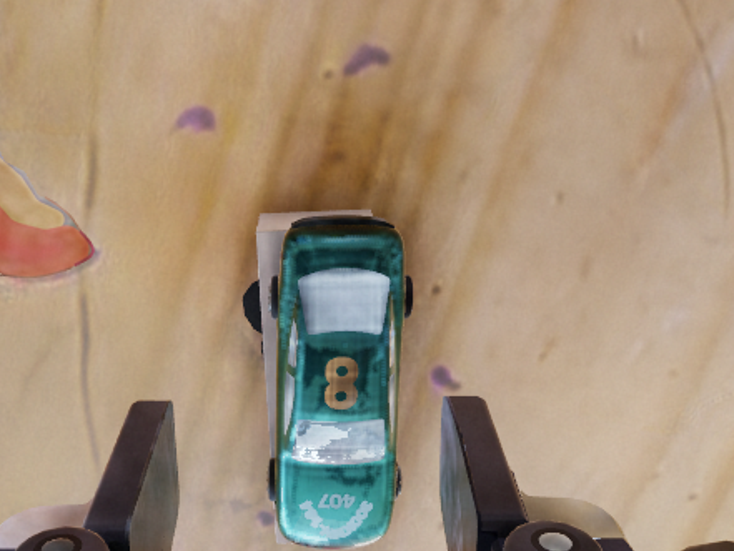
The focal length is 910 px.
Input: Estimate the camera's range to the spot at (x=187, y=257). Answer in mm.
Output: About 203 millimeters
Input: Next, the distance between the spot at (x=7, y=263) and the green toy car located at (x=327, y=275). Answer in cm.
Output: About 7.7 centimeters
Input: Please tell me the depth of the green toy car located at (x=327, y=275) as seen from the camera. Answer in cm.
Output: About 17.7 centimeters
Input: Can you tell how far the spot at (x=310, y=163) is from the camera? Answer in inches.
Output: About 7.8 inches
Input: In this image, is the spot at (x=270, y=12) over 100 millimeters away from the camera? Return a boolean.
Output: True
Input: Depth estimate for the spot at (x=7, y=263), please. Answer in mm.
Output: About 202 millimeters
